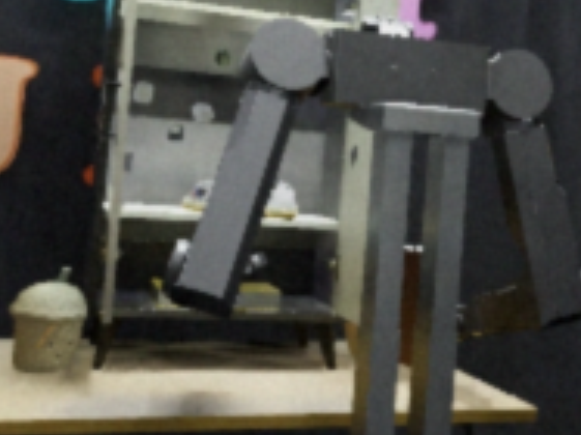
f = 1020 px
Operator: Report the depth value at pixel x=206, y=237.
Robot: Estimated at 1.49 m.
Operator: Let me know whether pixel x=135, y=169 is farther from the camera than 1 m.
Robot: yep
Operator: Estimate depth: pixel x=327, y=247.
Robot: Estimated at 2.42 m.
